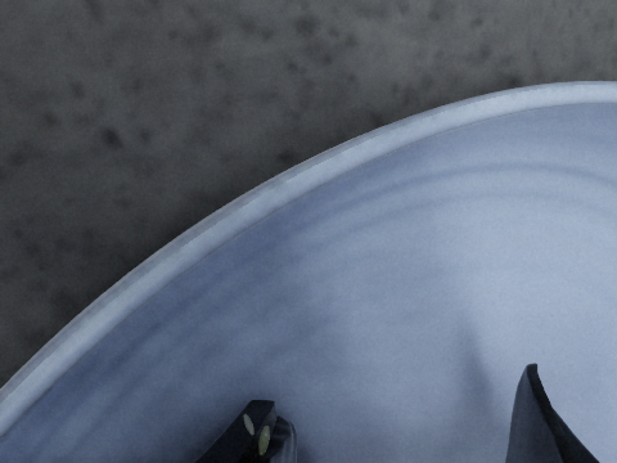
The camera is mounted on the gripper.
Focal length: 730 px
Q: Are my fingertips within 8.7 millimeters of pixel (410, 426)?
A. No
B. Yes
A: A
Q: how far do I still have to push forward to be even with pixel (615, 35)
A. 24 millimeters
B. 46 millimeters
C. 12 millimeters
A: B
Q: Horizontal and vertical move so the jaws point at pixel (615, 35)?
A. right: 42 millimeters / down: 64 millimeters
B. right: 42 millimeters / up: 64 millimeters
C. left: 42 millimeters / down: 64 millimeters
D. left: 42 millimeters / up: 64 millimeters
A: B
